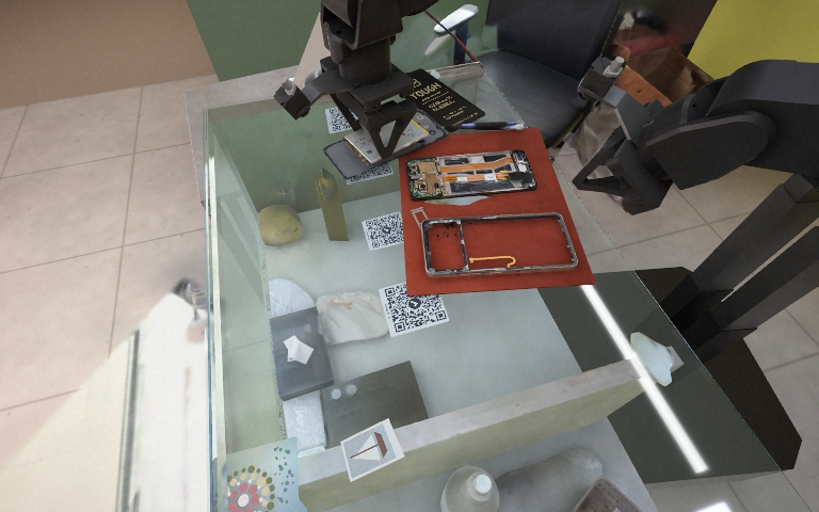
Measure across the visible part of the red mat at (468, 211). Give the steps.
Real size ≈ 20.3 cm
Edges: (402, 216), (567, 205)
Size in pixels = √((567 − 402)² + (216 − 205)²) = 165 px
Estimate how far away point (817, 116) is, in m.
0.288
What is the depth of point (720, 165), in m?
0.341
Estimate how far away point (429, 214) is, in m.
0.514
